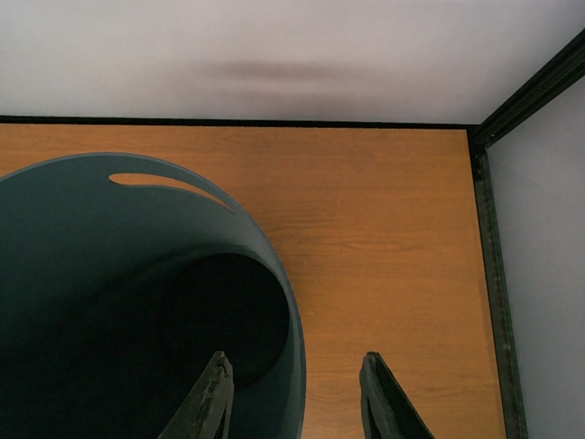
measured fingertip distance to point (11,250):
21.1 centimeters
end effector to point (580,257) axial:
20.2 centimeters
end effector lateral offset to point (580,257):
Right by 35.0 centimeters
L/R of point (152,69) w.r.t. gripper:
Left
